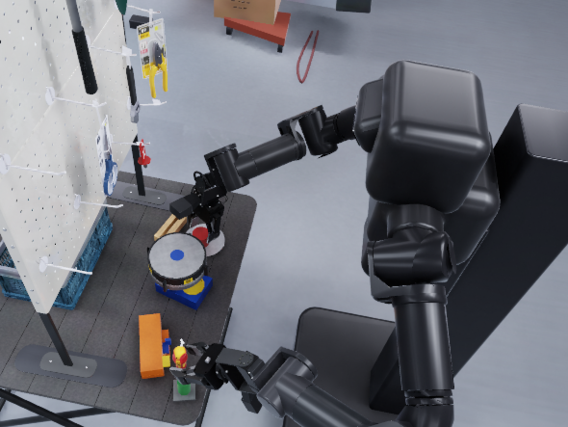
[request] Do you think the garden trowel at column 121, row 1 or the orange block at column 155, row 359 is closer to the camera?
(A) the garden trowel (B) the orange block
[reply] A
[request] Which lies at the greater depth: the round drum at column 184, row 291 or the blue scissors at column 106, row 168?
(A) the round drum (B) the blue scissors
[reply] A
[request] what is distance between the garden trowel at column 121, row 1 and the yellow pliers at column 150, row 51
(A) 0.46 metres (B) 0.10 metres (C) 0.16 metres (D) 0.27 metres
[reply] D
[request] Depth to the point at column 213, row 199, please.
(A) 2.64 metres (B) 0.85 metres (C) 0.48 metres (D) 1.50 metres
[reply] D
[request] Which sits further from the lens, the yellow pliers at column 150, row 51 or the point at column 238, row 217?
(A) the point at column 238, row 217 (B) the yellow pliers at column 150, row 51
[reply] A
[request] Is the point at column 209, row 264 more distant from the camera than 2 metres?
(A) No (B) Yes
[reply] A
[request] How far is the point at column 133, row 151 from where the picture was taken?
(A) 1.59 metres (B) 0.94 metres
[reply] A
